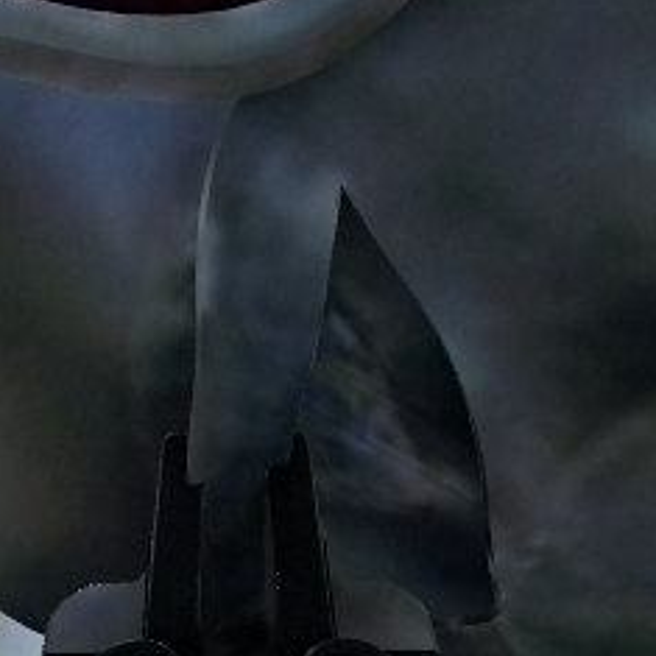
In this image, the depth of the spot at pixel (461, 40) is roughly 8.1 centimetres.
The distance between the lens and the spot at pixel (492, 255) is 9.0 centimetres.
Out of the spot at pixel (397, 397) and the spot at pixel (73, 484), closest to the camera is the spot at pixel (397, 397).
The spot at pixel (85, 621) appears at a camera distance of 8.7 centimetres.
The estimated depth of the spot at pixel (411, 40) from the camera is 8.3 centimetres.
A string stretched from the spot at pixel (411, 40) to the spot at pixel (73, 484) would measure 11.8 centimetres.
Straight-line distance, the spot at pixel (397, 397) to the spot at pixel (528, 249): 4.6 centimetres.
